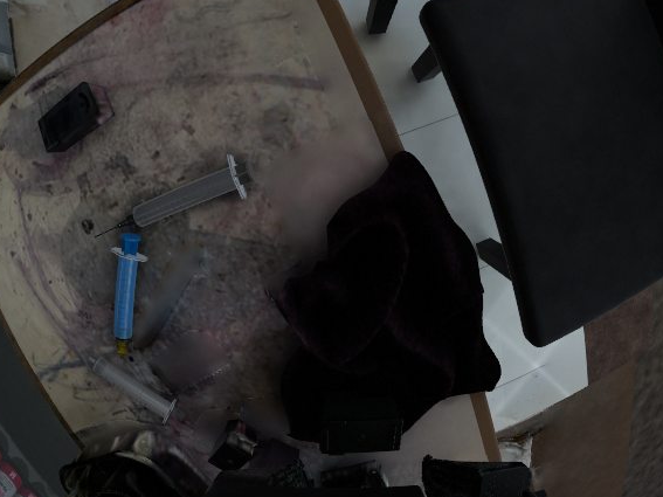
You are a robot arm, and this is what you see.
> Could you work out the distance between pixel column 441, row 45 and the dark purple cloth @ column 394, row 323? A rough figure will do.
Looks like 38 centimeters.
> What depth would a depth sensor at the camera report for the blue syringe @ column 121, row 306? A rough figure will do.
The depth is 25 centimeters.
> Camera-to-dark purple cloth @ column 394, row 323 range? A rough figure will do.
It's about 23 centimeters away.
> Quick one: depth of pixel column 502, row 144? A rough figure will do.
Close to 44 centimeters.
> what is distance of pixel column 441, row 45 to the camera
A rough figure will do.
Somewhere near 42 centimeters.
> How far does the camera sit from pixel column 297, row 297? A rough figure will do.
24 centimeters or so.
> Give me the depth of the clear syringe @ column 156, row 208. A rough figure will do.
About 23 centimeters.
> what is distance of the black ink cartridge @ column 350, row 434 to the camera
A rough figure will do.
Around 23 centimeters.
